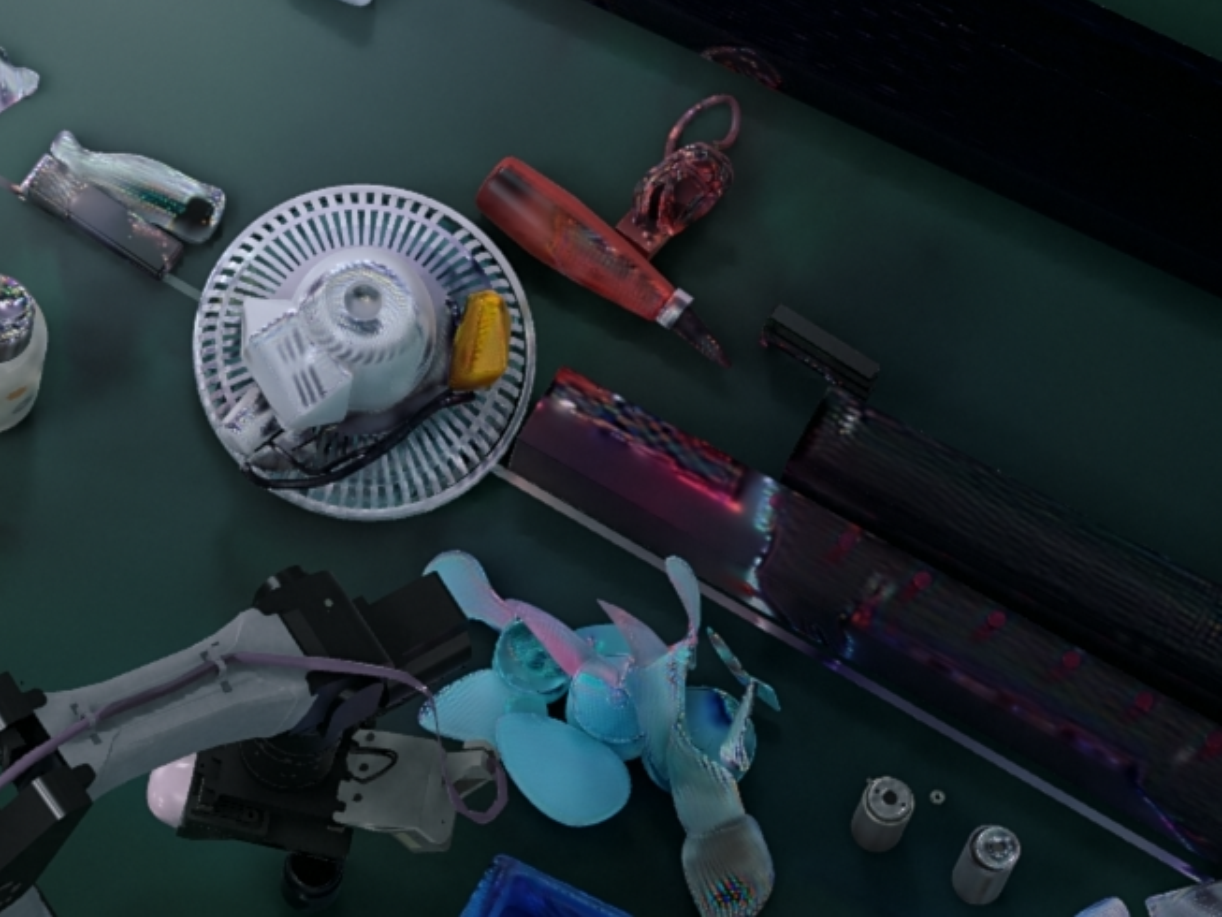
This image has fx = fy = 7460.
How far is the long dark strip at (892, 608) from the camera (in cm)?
477.0
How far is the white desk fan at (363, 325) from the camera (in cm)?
475.7
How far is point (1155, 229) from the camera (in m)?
4.77
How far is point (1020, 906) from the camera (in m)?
4.62
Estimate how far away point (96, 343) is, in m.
4.72
